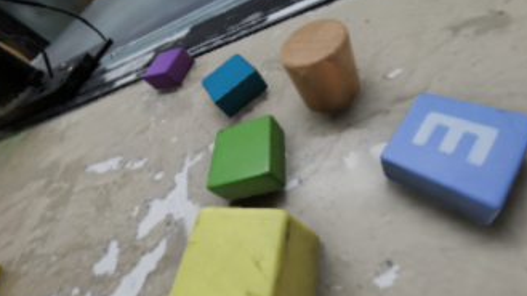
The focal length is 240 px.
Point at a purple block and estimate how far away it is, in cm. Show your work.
Position in the image: (178, 68)
Edges: (155, 88), (184, 49)
Size in the image = √((184 − 155)² + (88 − 49)²) = 49 px
Real size ≈ 3.9 cm
Distance = focal length × real size ÷ size in the image = 240 × 3.9 ÷ 49 = 19.1 cm
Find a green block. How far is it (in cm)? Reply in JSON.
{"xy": [260, 165], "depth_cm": 9.0}
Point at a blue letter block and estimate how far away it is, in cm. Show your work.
Position in the image: (447, 140)
Edges: (432, 199), (478, 104)
Size in the image = √((478 − 432)² + (199 − 104)²) = 106 px
Real size ≈ 3.1 cm
Distance = focal length × real size ÷ size in the image = 240 × 3.1 ÷ 106 = 7.0 cm
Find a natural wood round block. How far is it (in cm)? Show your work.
Position in the image: (330, 88)
Edges: (304, 25), (345, 106)
Size in the image = √((345 − 304)² + (106 − 25)²) = 91 px
Real size ≈ 3.9 cm
Distance = focal length × real size ÷ size in the image = 240 × 3.9 ÷ 91 = 10.3 cm
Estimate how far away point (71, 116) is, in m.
0.252
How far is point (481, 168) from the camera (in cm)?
6.0
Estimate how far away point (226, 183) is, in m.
0.092
